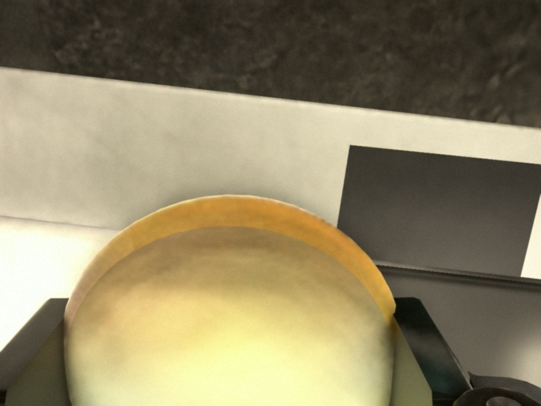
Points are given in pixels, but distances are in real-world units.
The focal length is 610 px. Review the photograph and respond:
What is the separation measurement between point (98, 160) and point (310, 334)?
6.7 cm

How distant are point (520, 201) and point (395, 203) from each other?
0.097 ft

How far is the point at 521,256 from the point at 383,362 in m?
0.059

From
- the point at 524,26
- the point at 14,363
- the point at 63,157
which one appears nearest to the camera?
the point at 14,363

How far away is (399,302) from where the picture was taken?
0.369ft

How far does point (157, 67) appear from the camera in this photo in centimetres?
90.2

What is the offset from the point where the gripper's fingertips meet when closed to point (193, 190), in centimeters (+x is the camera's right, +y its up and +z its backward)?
(-1.1, 2.9, -1.8)

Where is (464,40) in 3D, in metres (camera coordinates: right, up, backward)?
(0.289, 0.242, -0.902)

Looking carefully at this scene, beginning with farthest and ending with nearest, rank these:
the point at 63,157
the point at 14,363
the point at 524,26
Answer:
the point at 524,26 > the point at 63,157 > the point at 14,363

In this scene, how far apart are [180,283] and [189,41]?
84.0cm

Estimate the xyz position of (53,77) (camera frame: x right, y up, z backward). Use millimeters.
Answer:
(-48, 28, -134)

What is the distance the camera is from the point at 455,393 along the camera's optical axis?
0.267ft

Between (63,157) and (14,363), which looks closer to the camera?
(14,363)

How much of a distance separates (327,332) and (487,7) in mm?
901

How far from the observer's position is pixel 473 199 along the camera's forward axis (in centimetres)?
14.3

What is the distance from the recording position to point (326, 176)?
0.463 ft

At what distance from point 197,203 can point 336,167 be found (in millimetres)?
47

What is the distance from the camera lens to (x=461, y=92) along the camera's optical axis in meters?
0.921

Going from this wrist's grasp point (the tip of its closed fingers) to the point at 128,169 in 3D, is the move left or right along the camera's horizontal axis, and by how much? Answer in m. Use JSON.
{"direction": "left", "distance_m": 0.026}

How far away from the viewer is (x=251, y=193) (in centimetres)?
14.2

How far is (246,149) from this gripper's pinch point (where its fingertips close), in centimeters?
4.2

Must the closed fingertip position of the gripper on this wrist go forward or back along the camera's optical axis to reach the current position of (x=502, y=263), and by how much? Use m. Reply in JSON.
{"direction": "forward", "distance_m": 0.023}

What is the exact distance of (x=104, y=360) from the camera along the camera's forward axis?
10.3cm

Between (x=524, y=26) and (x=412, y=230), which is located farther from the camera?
(x=524, y=26)

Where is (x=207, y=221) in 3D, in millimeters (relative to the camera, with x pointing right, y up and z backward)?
(-10, -3, -100)

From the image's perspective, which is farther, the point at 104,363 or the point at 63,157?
the point at 63,157

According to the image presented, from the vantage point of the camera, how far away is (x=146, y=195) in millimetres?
141
